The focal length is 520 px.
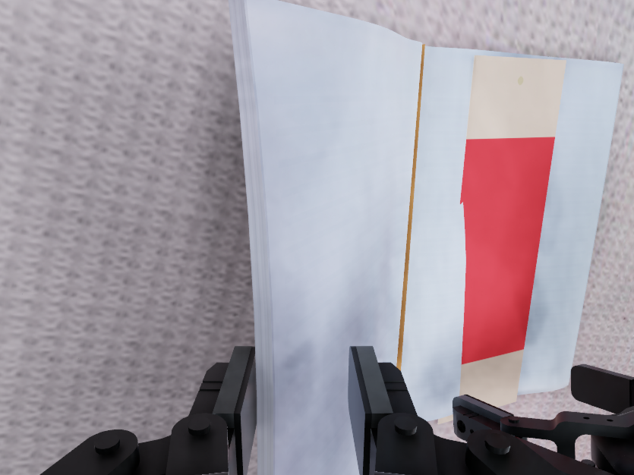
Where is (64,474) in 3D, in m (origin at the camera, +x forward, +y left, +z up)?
(0.098, 0.049, -0.046)

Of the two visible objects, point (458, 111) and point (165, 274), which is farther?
point (458, 111)

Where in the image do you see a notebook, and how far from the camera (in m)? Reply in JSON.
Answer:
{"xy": [380, 184], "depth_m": 0.207}

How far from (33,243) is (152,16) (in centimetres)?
9.9

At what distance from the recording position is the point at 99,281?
0.214 meters

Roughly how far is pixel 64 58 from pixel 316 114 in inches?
4.09

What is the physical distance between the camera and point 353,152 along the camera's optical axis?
0.177 metres

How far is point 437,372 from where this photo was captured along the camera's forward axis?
11.96 inches

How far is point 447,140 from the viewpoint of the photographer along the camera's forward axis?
26.9 centimetres

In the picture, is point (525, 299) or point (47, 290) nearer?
point (47, 290)

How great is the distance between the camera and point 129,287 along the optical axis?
0.220 meters

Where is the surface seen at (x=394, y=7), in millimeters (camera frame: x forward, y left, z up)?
(243, -35, 105)

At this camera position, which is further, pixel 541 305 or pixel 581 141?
pixel 541 305

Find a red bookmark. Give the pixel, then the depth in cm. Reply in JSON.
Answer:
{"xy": [522, 86], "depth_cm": 28.0}

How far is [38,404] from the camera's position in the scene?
0.215 meters

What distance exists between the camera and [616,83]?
0.311 m

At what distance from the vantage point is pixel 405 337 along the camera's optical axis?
11.41 inches

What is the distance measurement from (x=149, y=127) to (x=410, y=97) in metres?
0.114

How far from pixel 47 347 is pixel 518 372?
27.6 cm
